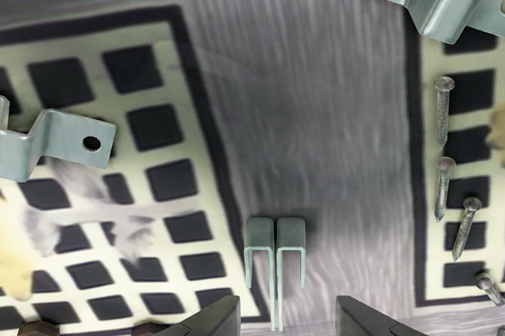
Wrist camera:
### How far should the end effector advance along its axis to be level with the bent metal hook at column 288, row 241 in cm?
About 1.2 cm

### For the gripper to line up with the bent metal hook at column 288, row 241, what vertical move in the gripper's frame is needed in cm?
1.5 cm up

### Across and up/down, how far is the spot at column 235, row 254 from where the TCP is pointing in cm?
1.8 cm left, then 0.2 cm up

